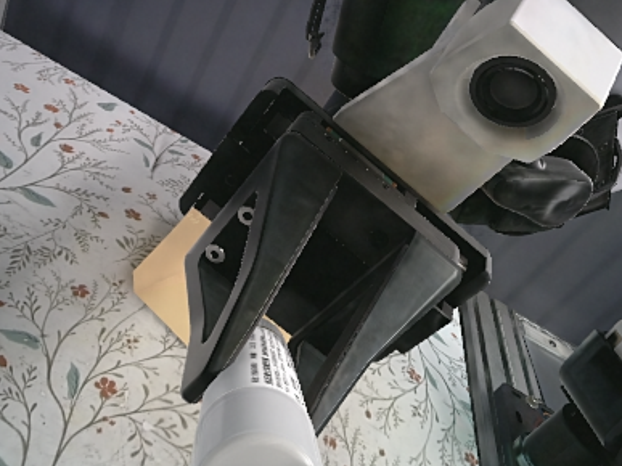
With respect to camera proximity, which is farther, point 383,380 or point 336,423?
point 383,380

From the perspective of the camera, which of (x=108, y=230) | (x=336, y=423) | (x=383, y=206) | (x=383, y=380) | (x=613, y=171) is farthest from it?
(x=383, y=380)

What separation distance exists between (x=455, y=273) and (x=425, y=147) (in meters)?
0.041

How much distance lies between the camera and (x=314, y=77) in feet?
2.399

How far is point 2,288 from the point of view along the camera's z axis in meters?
0.407

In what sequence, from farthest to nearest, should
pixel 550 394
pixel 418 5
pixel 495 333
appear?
pixel 495 333 → pixel 550 394 → pixel 418 5

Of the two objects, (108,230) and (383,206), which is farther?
(108,230)

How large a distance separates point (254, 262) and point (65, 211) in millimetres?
406

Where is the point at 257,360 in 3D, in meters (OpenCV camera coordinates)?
(-0.013, 0.031, 0.143)

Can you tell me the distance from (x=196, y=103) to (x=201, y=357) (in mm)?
667

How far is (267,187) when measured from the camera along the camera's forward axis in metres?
0.173

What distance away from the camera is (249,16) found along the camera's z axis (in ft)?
2.331

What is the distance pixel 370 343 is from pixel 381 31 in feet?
0.439

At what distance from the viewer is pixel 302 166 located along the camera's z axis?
177mm

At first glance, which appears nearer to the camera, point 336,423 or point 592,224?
point 336,423

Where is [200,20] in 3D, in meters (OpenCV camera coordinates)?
(-0.136, -0.256, 0.722)

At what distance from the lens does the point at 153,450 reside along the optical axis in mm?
372

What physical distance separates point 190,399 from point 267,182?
2.58 inches

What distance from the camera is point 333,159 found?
185mm

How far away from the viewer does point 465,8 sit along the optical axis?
0.581 feet

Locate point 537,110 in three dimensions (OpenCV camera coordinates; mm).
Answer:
(54, -29, 150)

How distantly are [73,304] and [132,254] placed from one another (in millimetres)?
90

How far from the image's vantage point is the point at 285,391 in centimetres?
12.8
